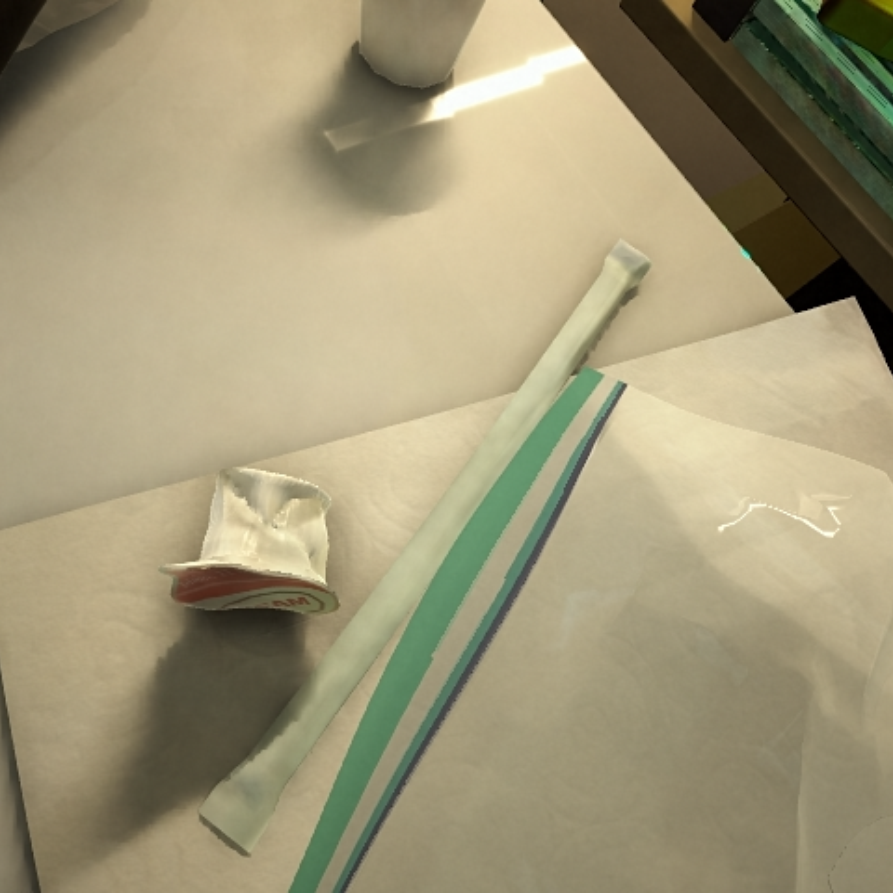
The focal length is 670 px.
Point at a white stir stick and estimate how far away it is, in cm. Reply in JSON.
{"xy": [227, 808], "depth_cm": 14.3}
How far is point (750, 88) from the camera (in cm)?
47.0
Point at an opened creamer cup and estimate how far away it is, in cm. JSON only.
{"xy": [250, 546], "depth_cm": 13.5}
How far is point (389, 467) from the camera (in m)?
0.182
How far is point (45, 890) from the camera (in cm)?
13.2
